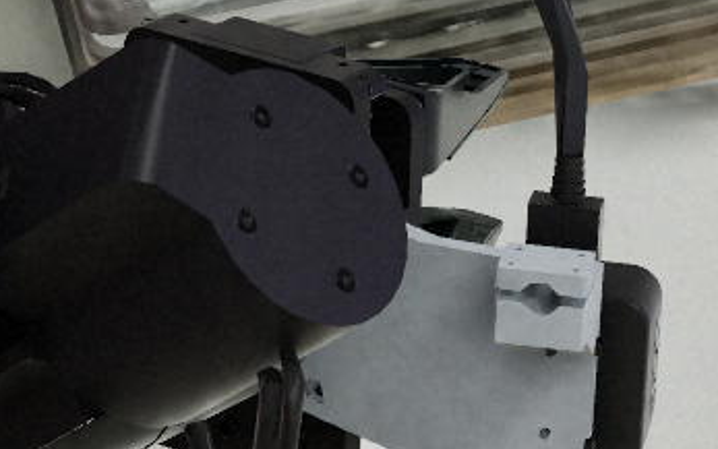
(1) Between the point at [114, 325] and the point at [710, 52], which is at greater depth? Tell me briefly.
Solution: The point at [710, 52] is deeper.
(2) I want to know how far the point at [270, 361] is from the camera. No need to be exact. Tell me briefly.
Solution: Roughly 100 cm.
(3) Quick check: how far is the point at [270, 361] from the point at [114, 325]? No need to be exact. Tell me briefly.
Solution: The distance is about 3 cm.
(4) If I'm looking through this camera, how far away is the point at [205, 197]? No need to be exact. Tell me briefly.
Solution: I'd estimate 97 cm.
(5) If I'm looking through this camera, how far away is the point at [526, 365]? No need to be exact. Tell me briefly.
Solution: Somewhere near 108 cm.
